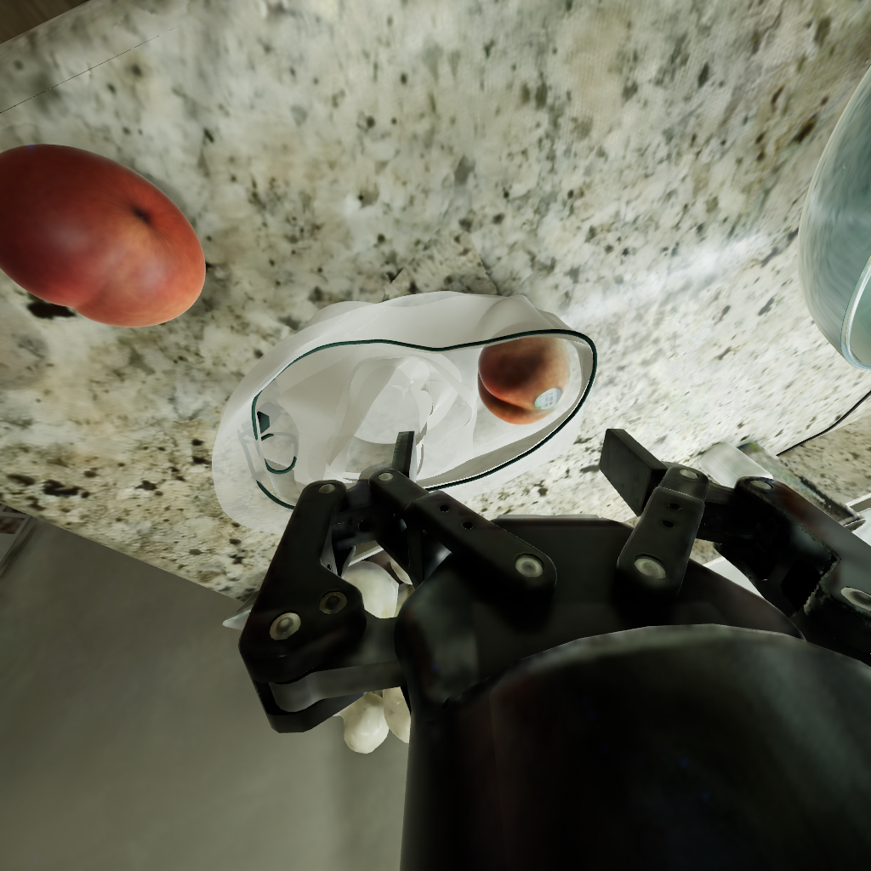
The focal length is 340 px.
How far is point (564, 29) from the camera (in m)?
0.156
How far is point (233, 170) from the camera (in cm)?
15.7
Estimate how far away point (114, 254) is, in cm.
12.0
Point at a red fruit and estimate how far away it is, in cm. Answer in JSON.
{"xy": [88, 200], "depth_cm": 11.3}
